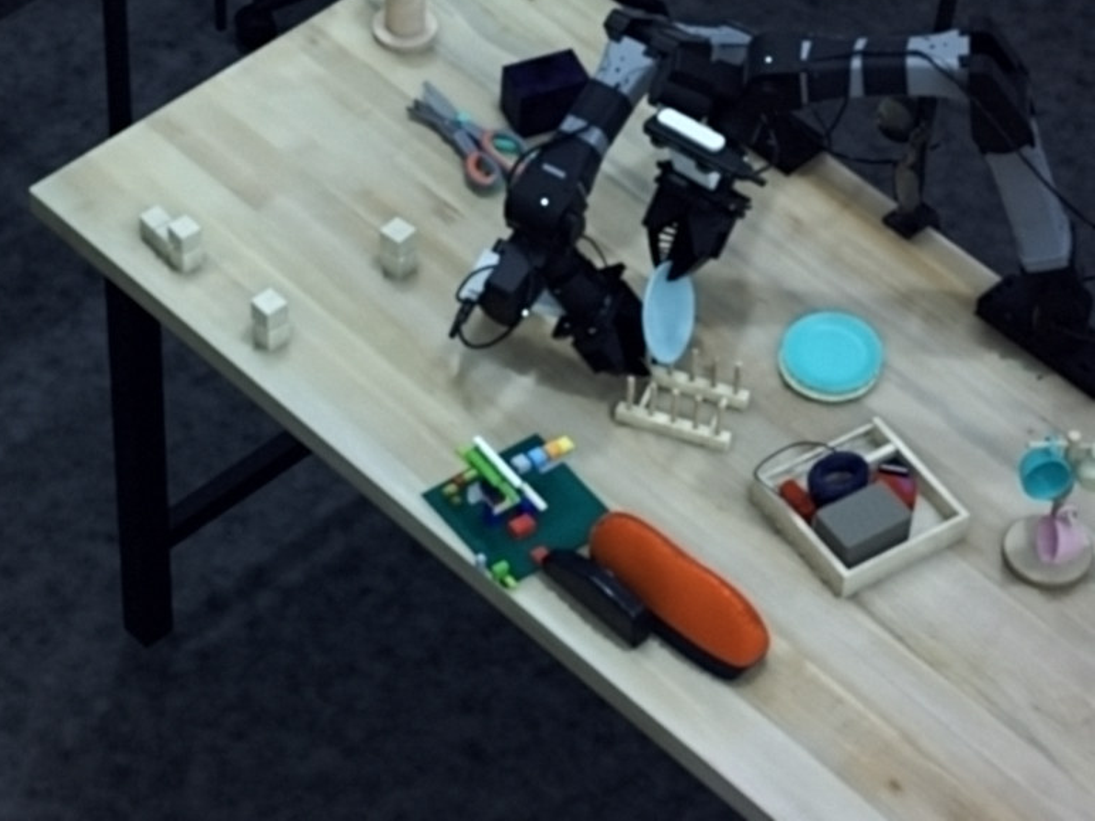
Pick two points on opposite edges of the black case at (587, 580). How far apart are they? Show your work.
Actual size ~ 14.5 cm
Edge pixels: (551, 550), (649, 633)
Apparent size = sqrt((649 - 551)**2 + (633 - 550)**2) = 128 px
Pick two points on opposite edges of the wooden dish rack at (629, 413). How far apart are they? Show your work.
Actual size ~ 9.9 cm
Edge pixels: (673, 435), (697, 351)
Apparent size = sqrt((697 - 673)**2 + (435 - 351)**2) = 87 px
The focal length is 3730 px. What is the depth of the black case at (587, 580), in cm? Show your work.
Distance = focal length * actual size / apparent size = 3730 * 14.5 / 128 = 422.5 cm
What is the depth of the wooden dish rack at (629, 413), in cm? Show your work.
Distance = focal length * actual size / apparent size = 3730 * 9.9 / 87 = 424.4 cm
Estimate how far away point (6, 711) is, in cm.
498.3
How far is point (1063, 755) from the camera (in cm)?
390.9
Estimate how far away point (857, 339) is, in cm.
429.5
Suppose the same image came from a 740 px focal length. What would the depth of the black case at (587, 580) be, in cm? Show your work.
Distance = focal length * actual size / apparent size = 740 * 14.5 / 128 = 83.8 cm
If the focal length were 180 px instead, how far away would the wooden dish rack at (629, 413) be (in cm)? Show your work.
Distance = focal length * actual size / apparent size = 180 * 9.9 / 87 = 20.5 cm
